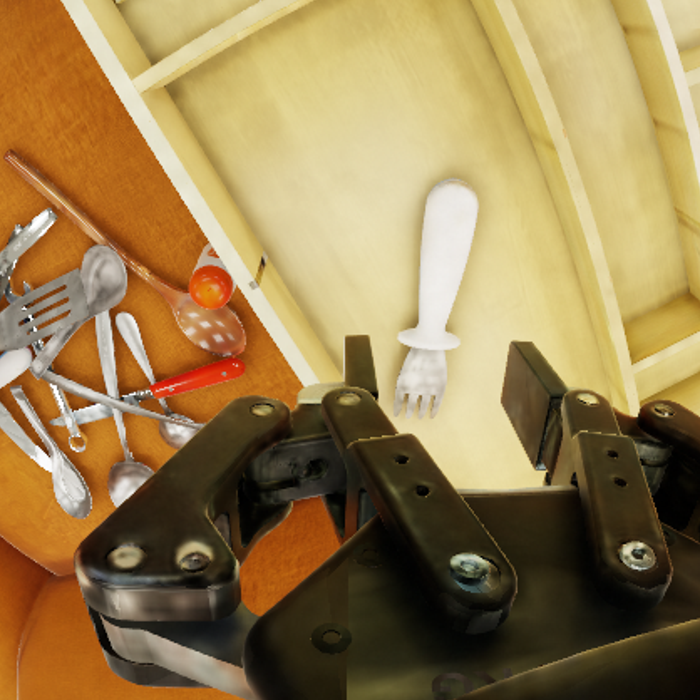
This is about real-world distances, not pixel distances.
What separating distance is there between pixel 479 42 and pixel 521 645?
0.770 ft

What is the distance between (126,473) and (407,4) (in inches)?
18.18

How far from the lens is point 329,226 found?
263mm

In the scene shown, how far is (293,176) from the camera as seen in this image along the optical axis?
0.250 metres

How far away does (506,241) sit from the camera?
26.9 cm

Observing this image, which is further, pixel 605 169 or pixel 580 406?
pixel 605 169

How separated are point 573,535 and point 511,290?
214 millimetres

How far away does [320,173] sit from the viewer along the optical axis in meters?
0.249

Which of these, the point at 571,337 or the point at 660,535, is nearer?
the point at 660,535

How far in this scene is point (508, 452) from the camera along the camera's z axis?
34.2cm

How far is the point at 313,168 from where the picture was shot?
248 millimetres

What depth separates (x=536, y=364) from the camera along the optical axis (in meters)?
0.147

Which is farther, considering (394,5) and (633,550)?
(394,5)

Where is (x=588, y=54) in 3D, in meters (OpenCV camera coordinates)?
(0.112, -0.135, 0.219)

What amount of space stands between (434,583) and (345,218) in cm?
21.5

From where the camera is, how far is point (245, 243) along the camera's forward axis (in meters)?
0.247

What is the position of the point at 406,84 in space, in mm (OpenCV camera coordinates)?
(26, -117, 228)
